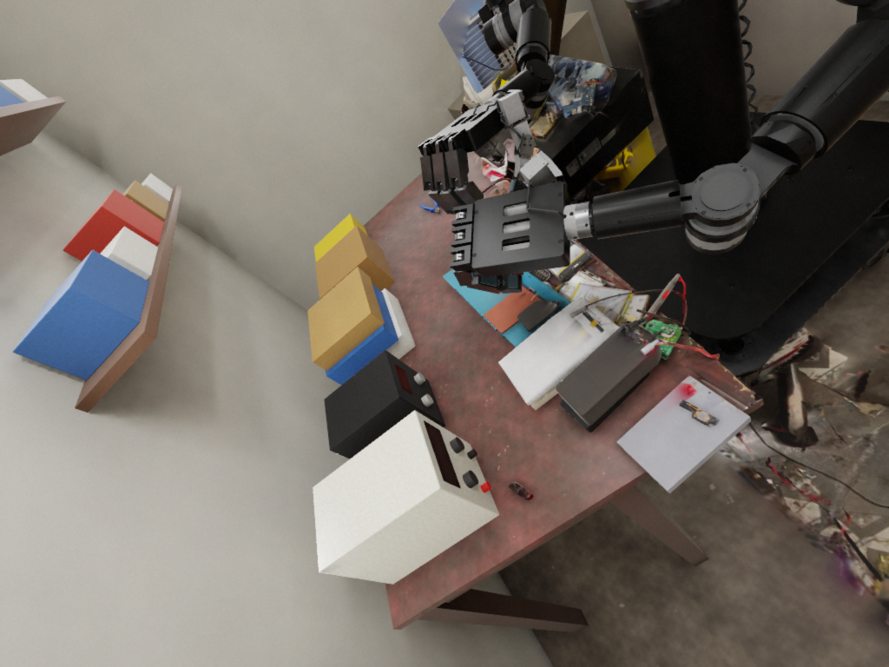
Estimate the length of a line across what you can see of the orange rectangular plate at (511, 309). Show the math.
True size ≈ 9.5 cm
Endpoints: (492, 324), (533, 293)
Apparent size = √((533 − 492)² + (324 − 293)²) = 51 px
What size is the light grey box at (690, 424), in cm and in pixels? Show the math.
True size ≈ 13.1 cm
Endpoints: (643, 468), (721, 397)
Apparent size = √((721 − 643)² + (468 − 397)²) = 105 px
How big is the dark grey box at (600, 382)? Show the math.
True size ≈ 16.2 cm
Endpoints: (568, 414), (651, 333)
Apparent size = √((651 − 568)² + (414 − 333)²) = 116 px
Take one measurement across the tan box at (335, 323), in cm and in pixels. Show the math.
True size ≈ 18.5 cm
Endpoints: (310, 346), (374, 291)
Apparent size = √((374 − 310)² + (346 − 291)²) = 84 px
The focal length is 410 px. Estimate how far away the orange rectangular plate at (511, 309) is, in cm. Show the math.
Depth = focal length × true size / apparent size = 410 × 9.5 / 51 = 76.4 cm
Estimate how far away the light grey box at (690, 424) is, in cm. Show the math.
Depth = focal length × true size / apparent size = 410 × 13.1 / 105 = 51.2 cm
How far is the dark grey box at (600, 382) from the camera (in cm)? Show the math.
Depth = focal length × true size / apparent size = 410 × 16.2 / 116 = 57.3 cm
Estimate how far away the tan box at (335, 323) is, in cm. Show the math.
Depth = focal length × true size / apparent size = 410 × 18.5 / 84 = 90.3 cm
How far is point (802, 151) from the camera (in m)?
0.42
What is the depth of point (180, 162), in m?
1.54
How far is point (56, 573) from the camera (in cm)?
44.7
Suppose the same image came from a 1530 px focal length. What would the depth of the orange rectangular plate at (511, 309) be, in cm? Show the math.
Depth = focal length × true size / apparent size = 1530 × 9.5 / 51 = 285.0 cm
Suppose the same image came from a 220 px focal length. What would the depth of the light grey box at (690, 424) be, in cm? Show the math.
Depth = focal length × true size / apparent size = 220 × 13.1 / 105 = 27.4 cm
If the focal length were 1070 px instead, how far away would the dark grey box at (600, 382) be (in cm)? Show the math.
Depth = focal length × true size / apparent size = 1070 × 16.2 / 116 = 149.4 cm
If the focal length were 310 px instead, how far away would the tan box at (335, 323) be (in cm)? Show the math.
Depth = focal length × true size / apparent size = 310 × 18.5 / 84 = 68.3 cm
